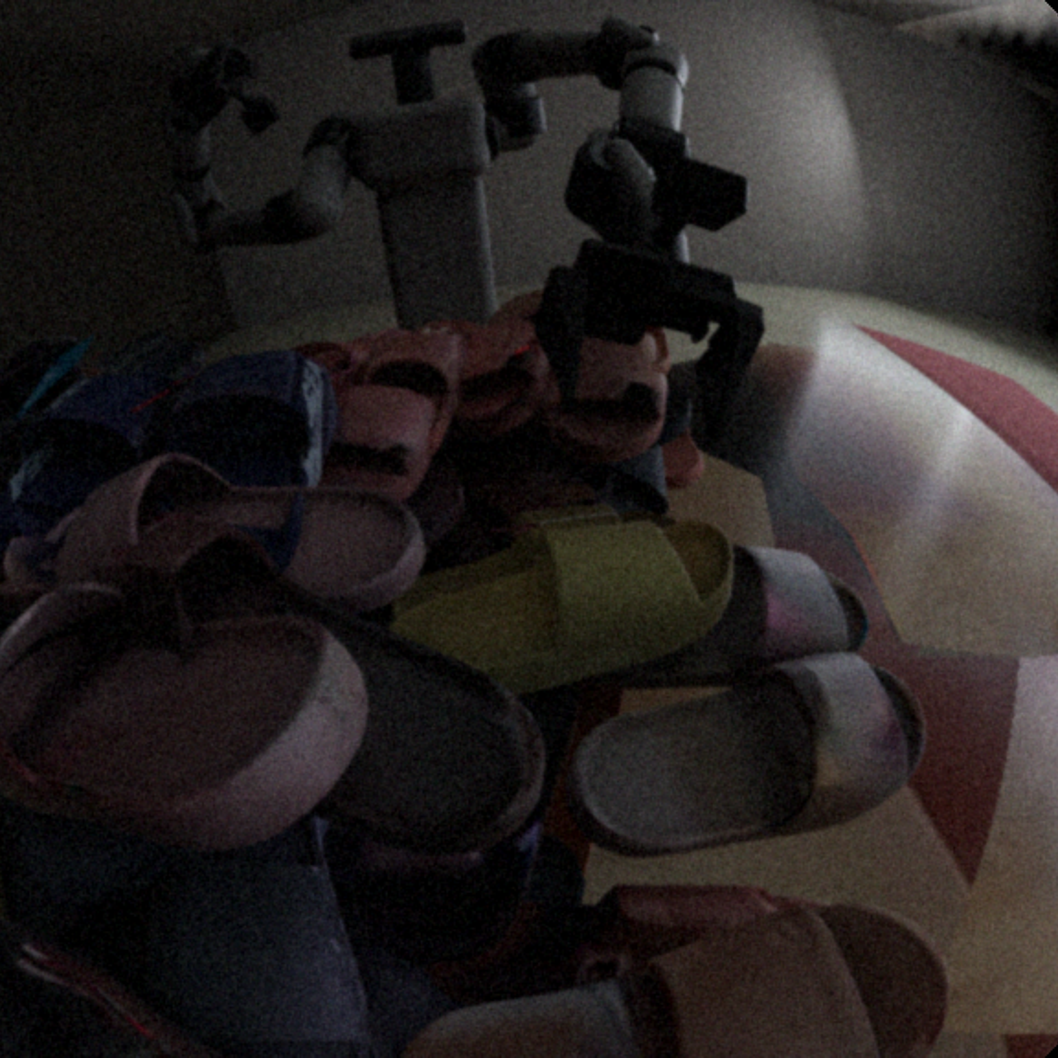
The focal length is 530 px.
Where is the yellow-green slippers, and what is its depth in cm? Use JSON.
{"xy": [641, 585], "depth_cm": 28.1}
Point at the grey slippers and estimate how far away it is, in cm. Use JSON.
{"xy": [836, 726], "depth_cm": 23.1}
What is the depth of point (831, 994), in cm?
10.8
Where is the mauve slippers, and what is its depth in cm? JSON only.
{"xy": [146, 730], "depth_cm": 15.2}
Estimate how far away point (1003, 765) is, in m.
0.842
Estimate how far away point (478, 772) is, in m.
0.183
